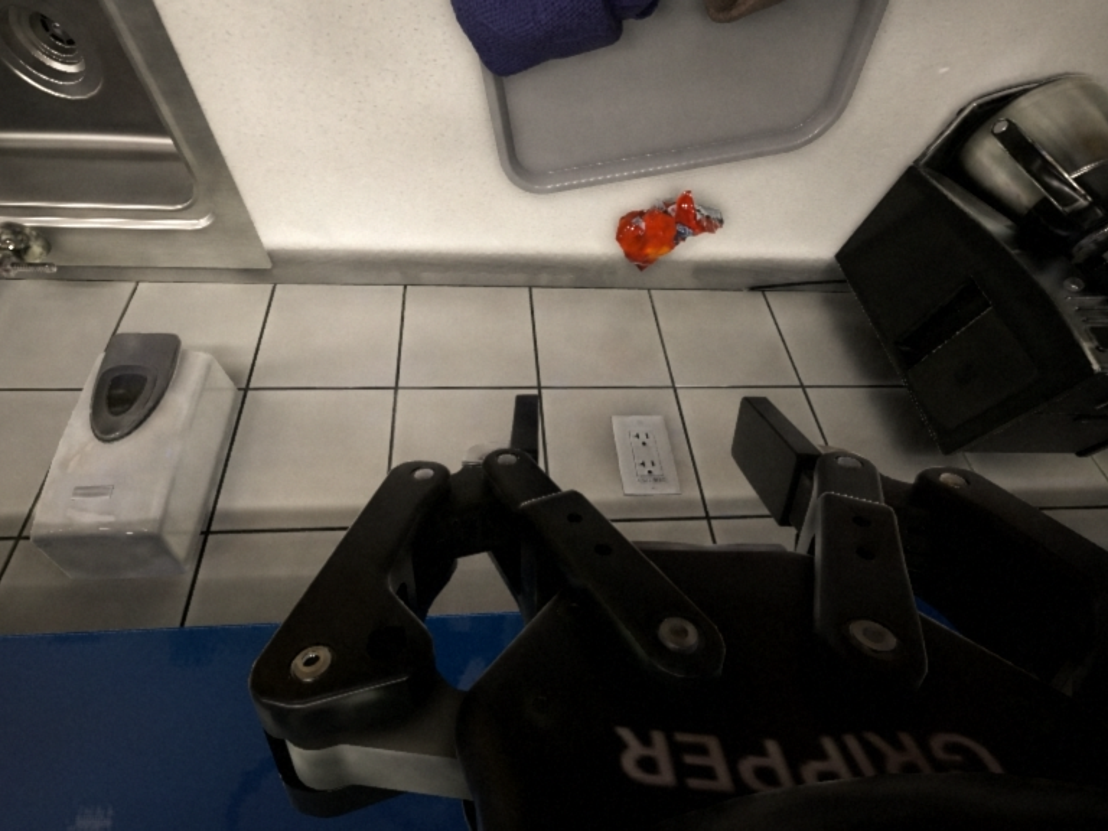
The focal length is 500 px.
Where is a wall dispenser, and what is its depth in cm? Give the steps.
Location: (127, 404)
Edge pixels: (107, 444), (152, 333)
Apparent size = √((152 - 107)² + (444 - 333)²) = 120 px
Physical size ≈ 14.0 cm
Depth = focal length · physical size / apparent size = 500 · 14.0 / 120 = 58.3 cm
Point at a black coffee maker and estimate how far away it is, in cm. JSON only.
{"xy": [1100, 378], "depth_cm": 49.1}
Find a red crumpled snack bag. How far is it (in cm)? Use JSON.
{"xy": [644, 237], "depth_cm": 72.3}
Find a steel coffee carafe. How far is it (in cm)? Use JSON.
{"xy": [1088, 140], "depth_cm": 53.9}
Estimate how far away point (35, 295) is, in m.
0.747
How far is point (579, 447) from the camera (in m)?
0.680
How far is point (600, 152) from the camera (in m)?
0.638
